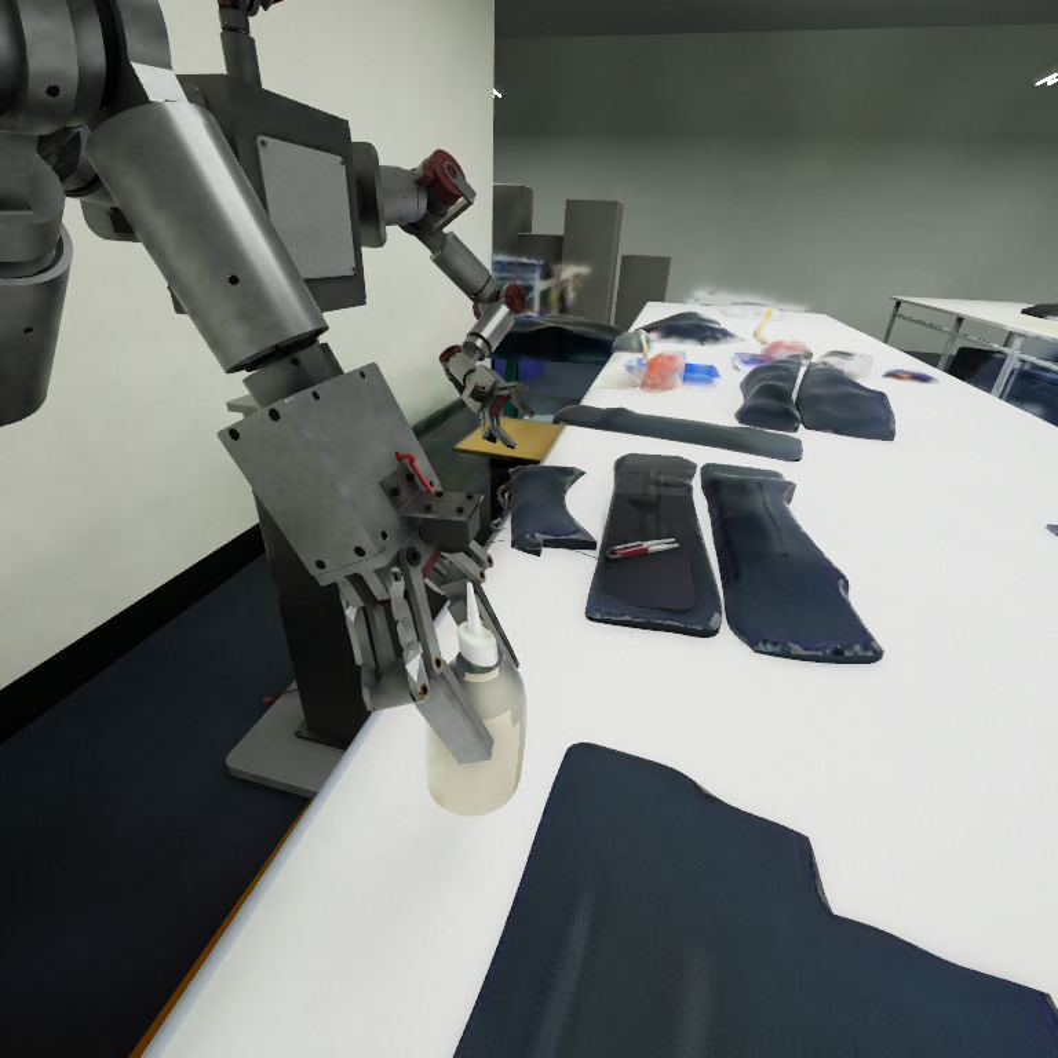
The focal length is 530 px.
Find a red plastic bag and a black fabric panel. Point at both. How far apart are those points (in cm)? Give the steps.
Red plastic bag: pixel (657, 368), depth ≈ 160.3 cm
Black fabric panel: pixel (639, 485), depth ≈ 89.7 cm
Gap in the image plane ≈ 46.2 cm
Depth gap = 160.3 - 89.7 = 70.6 cm
Straight-line distance = sqrt(gap in the image plane^2 + depth gap^2) = sqrt(46.2^2 + 70.6^2) = 84.4 cm
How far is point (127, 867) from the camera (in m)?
1.056
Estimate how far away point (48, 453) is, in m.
1.293
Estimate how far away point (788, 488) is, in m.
0.913
